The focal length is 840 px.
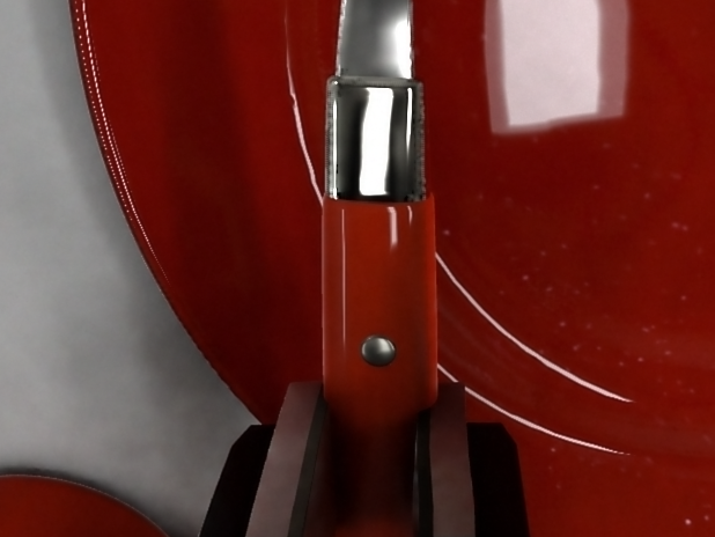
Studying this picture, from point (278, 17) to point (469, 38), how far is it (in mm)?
36

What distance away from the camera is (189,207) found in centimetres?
15.9

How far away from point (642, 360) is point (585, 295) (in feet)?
0.076

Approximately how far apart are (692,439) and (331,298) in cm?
12.0

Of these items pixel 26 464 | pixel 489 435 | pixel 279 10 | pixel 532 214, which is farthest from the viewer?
pixel 26 464

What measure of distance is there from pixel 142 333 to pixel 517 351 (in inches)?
3.38

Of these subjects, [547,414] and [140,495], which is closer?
[547,414]

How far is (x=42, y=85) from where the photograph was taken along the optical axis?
0.173 m

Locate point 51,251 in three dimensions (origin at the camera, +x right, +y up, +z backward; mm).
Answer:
(-66, 3, -189)

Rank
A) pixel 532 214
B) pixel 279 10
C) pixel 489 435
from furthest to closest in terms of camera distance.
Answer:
pixel 532 214 → pixel 279 10 → pixel 489 435

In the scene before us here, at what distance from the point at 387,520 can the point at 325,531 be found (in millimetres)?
12

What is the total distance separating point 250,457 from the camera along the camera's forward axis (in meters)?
0.116

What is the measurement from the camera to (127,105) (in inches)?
5.89

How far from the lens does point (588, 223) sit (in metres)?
0.174

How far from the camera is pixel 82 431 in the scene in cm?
21.2

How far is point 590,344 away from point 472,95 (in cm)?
6.4

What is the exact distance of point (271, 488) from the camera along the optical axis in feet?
0.336

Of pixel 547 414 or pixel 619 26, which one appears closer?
pixel 619 26

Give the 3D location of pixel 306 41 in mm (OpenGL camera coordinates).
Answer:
(-9, 40, -153)

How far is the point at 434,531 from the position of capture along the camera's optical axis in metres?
0.094

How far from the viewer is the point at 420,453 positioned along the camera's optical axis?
0.108 meters

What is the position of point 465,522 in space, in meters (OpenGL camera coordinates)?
(0.012, -0.029, -0.095)

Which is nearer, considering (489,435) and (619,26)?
(489,435)
